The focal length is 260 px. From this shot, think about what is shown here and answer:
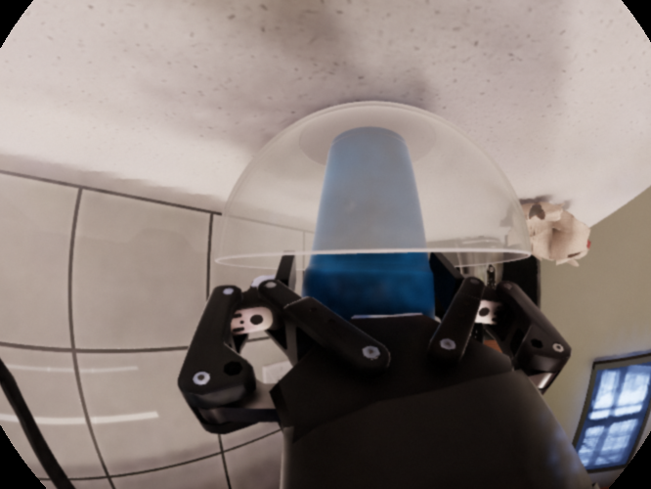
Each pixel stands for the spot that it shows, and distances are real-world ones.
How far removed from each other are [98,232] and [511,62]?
1.338ft

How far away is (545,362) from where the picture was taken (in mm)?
64

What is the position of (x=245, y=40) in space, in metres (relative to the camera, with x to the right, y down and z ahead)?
(-0.034, -0.086, 0.083)

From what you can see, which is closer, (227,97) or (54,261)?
(227,97)

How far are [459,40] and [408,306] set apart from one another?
0.127m

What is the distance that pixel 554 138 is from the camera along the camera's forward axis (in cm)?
13.1

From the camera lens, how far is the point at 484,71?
0.300 feet

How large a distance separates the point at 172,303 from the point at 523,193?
48.2 centimetres

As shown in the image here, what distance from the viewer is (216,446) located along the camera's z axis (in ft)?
1.022

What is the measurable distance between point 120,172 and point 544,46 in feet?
1.117

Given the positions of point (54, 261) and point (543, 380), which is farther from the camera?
point (54, 261)

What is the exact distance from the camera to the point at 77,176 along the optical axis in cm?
19.1

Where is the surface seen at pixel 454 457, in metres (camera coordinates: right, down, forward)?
(0.019, 0.031, 0.026)

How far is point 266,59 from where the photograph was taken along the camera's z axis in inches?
3.77

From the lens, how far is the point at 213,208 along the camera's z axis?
0.357 meters

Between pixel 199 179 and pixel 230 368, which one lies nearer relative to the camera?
pixel 230 368

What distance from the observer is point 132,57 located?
0.076 meters
